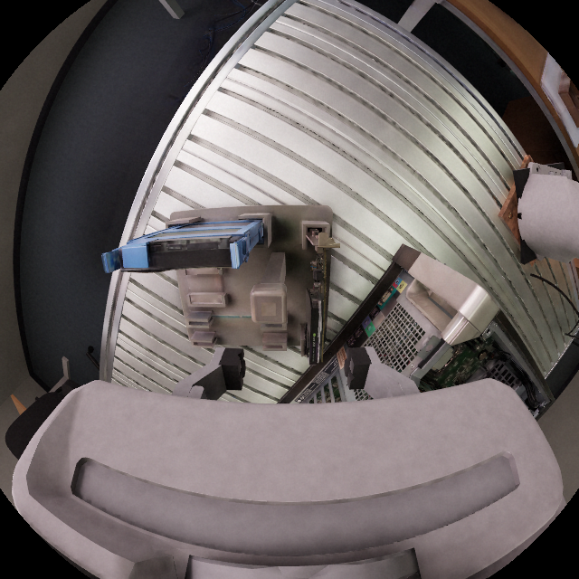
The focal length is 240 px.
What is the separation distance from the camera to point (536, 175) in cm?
21.6

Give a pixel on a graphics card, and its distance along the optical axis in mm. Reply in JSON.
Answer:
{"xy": [317, 311], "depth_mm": 264}

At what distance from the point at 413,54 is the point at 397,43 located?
1.14 inches

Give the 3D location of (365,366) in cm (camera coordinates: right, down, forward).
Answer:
(3.8, 3.8, 11.2)

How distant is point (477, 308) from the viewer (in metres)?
0.159

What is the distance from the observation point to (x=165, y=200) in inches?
11.55

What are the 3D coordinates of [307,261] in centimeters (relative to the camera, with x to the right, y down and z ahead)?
(2.3, -3.8, 31.7)

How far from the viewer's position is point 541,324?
0.368m

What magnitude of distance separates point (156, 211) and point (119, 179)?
1.142 m

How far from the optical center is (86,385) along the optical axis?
0.240ft

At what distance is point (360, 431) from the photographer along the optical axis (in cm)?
6.6

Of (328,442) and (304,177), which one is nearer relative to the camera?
(328,442)

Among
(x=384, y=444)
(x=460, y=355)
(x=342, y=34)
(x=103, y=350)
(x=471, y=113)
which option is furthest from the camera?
(x=103, y=350)

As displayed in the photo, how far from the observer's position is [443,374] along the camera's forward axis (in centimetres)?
37.5

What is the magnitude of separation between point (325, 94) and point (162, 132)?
111.7cm

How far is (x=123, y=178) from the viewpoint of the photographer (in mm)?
1009

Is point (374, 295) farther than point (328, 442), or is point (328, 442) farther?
point (374, 295)

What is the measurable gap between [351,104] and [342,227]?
0.172 meters

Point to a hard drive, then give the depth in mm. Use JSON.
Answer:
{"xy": [214, 251], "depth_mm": 162}
